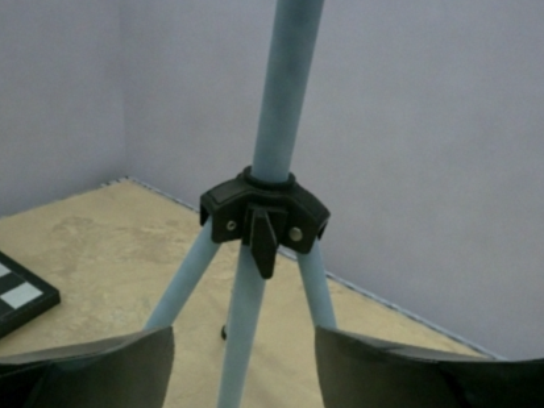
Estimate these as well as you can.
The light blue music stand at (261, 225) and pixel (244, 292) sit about 69 mm from each other.
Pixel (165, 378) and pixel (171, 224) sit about 586 mm from each other.
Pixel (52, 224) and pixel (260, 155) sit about 592 mm from each other.
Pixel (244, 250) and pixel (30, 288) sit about 398 mm from each other.
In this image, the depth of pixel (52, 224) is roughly 590 mm.
